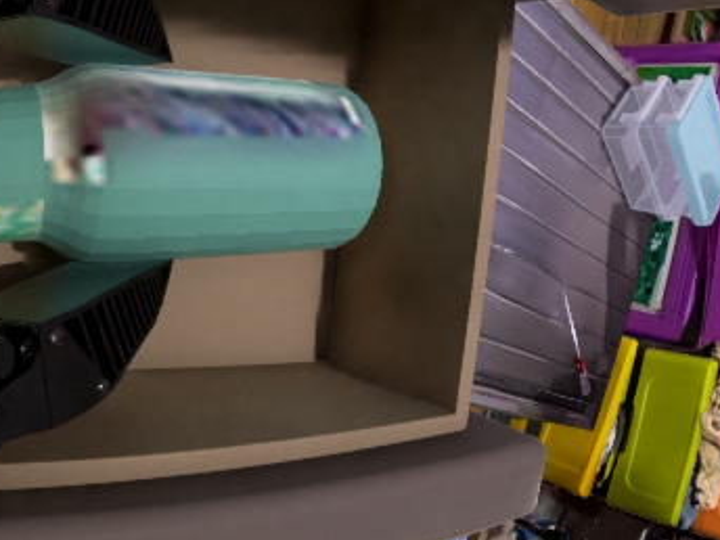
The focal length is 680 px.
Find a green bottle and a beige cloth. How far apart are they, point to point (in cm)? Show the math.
Green bottle: at (222, 168), depth ~ 16.4 cm
Beige cloth: at (718, 444), depth ~ 107.7 cm
Gap in the image plane ~ 74.1 cm
Depth gap = 107.7 - 16.4 = 91.3 cm
Distance = sqrt(gap in the image plane**2 + depth gap**2) = sqrt(74.1**2 + 91.3**2) = 117.6 cm
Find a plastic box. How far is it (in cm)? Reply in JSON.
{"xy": [670, 195], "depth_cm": 59.5}
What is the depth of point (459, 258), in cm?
21.7
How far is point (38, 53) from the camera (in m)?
0.146
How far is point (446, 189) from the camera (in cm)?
22.4
